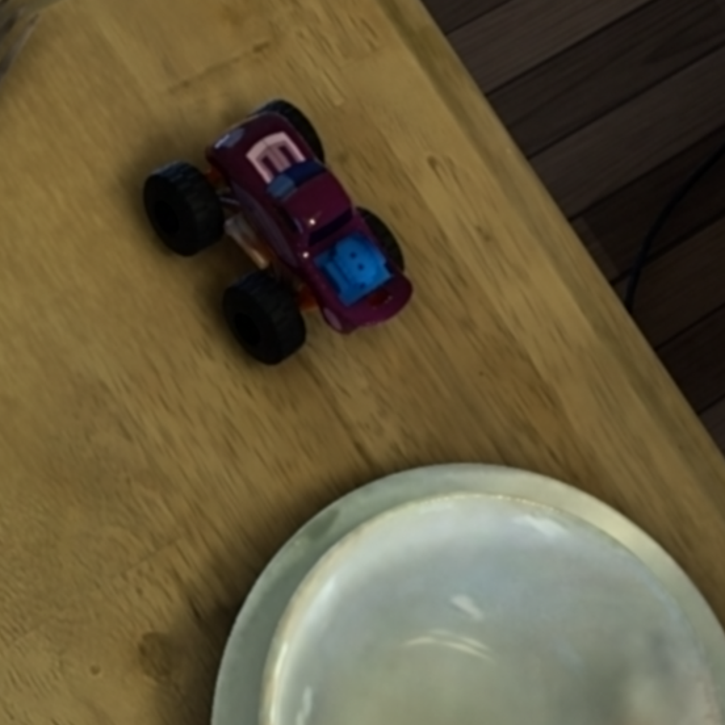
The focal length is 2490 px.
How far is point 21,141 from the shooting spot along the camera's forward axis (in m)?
0.74

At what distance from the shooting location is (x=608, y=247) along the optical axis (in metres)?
1.89

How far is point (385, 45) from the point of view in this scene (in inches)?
31.26

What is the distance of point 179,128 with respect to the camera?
0.76 meters

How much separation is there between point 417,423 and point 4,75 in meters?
0.16

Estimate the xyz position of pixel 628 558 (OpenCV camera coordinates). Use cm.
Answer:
(7.6, 5.6, 71.4)

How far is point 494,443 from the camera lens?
76.6 cm

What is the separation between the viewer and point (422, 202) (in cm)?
78.2

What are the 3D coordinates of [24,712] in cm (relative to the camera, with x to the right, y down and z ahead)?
(-9.3, 9.7, 68.9)

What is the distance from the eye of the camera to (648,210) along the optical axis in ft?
6.26

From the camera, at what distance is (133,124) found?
0.75 metres
